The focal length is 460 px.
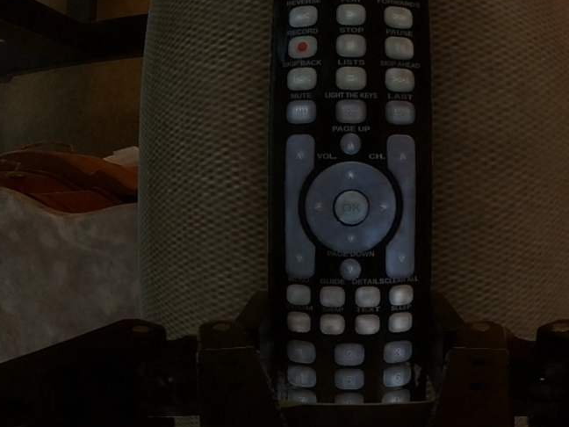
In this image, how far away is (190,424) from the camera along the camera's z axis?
7.98 inches

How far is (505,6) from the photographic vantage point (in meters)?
0.15

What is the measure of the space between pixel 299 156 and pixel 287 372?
0.07 m

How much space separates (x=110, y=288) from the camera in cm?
34.8

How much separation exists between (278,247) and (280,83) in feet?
0.16

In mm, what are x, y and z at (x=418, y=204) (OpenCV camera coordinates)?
(38, -2, 128)

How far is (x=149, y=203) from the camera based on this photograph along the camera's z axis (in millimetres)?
209

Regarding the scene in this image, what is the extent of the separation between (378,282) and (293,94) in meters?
0.06

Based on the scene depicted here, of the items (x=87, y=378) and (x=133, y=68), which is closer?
(x=87, y=378)

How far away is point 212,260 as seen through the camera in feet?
0.60

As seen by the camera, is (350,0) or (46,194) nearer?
(350,0)

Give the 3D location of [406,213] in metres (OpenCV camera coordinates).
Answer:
(0.034, 0.000, 0.126)

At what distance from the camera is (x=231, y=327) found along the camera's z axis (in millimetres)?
107

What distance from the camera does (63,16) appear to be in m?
0.67

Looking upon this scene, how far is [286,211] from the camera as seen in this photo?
5.17 inches

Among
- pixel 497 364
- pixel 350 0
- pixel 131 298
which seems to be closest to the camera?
pixel 497 364

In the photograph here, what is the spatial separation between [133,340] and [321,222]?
0.198 ft
